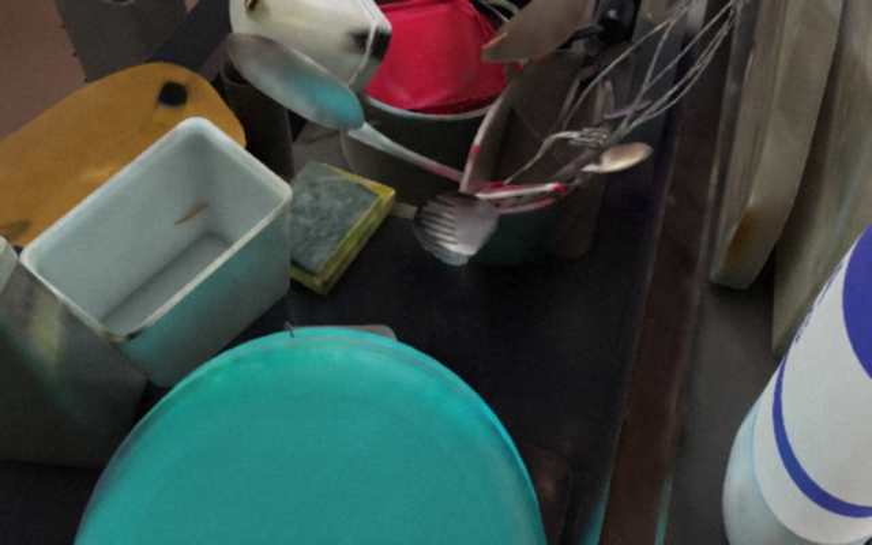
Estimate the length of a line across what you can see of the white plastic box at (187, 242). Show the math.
Physical size ≈ 16.7 cm
Opposite edges: (90, 327), (270, 171)
Size in the image = √((270 − 90)² + (327 − 171)²) = 238 px
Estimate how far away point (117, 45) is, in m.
1.18
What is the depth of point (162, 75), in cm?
76.2
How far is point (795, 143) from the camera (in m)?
0.31
